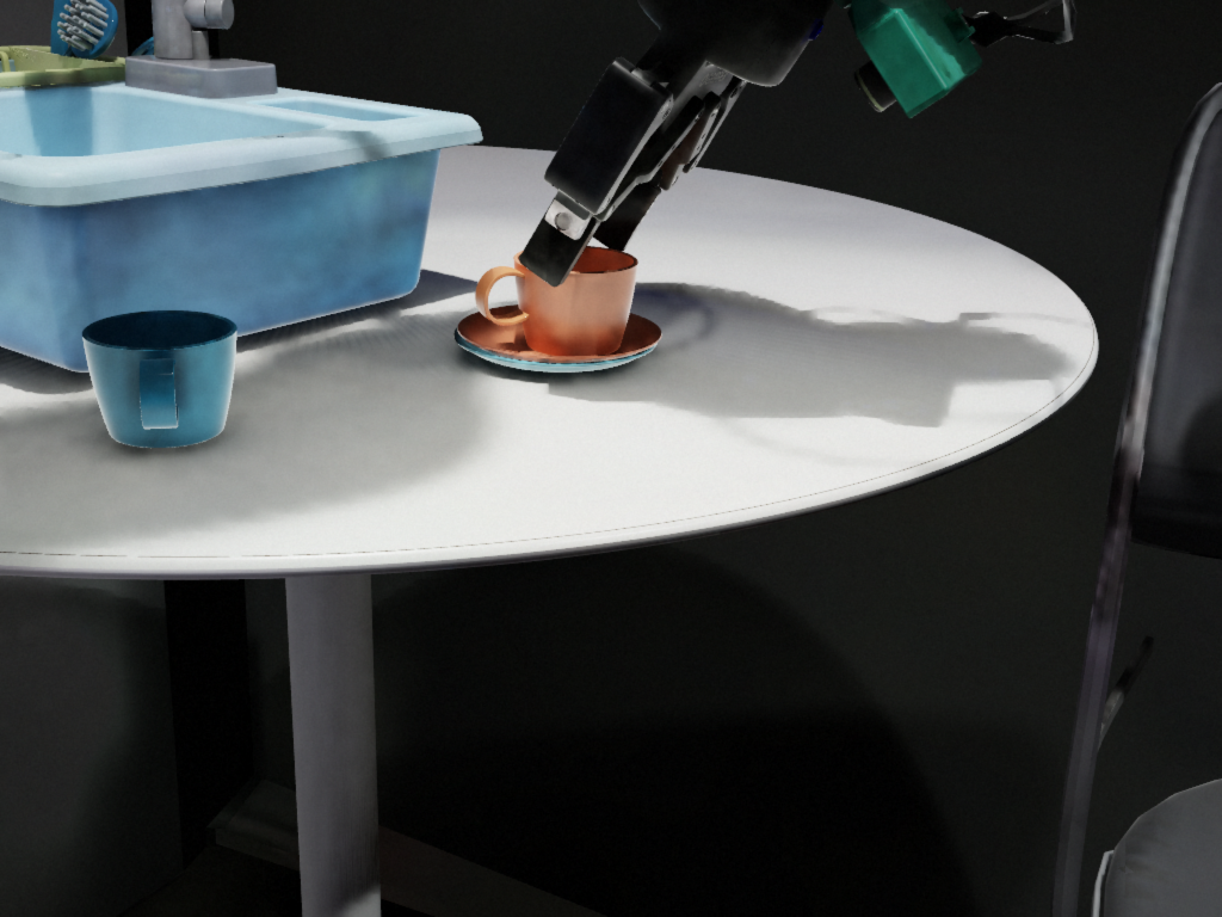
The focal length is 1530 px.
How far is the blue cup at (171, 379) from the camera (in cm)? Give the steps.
Real size ≈ 5.3 cm
Opposite edges: (90, 379), (233, 379)
Apparent size = 233 - 90 = 143 px
Depth = focal length × real size / apparent size = 1530 × 5.3 / 143 = 56.7 cm
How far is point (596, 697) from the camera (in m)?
1.912
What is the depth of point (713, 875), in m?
1.895
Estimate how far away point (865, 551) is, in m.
1.661
